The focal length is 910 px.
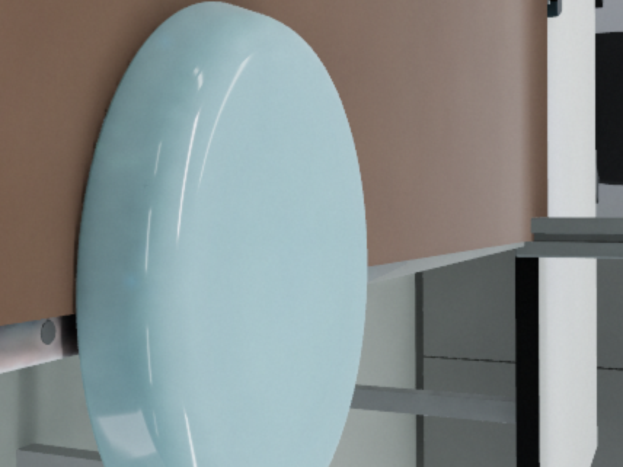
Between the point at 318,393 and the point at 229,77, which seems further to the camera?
the point at 318,393

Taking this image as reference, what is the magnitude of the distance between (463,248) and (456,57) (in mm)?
135

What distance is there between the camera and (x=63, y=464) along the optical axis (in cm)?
129.8

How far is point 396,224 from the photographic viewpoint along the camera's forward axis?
501mm

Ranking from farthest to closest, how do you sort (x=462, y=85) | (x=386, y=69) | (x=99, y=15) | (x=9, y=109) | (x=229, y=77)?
(x=462, y=85), (x=386, y=69), (x=229, y=77), (x=99, y=15), (x=9, y=109)

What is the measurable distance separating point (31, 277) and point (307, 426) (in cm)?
13.5

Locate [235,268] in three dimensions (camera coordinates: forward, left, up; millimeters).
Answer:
(264, 22, -10)

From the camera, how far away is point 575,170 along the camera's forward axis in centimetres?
136.1

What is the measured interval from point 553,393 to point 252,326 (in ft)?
2.998

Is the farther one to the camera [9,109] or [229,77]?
[229,77]

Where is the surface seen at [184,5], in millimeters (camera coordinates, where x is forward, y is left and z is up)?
(281, 40, 71)

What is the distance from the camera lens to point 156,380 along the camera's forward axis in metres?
0.233

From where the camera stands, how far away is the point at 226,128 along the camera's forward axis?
0.257 metres

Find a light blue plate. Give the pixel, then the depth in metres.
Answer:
[198, 156], 0.243 metres

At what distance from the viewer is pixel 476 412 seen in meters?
1.695

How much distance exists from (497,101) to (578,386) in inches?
29.24

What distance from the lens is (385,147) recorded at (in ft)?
1.574

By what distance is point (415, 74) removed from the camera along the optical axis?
21.10 inches
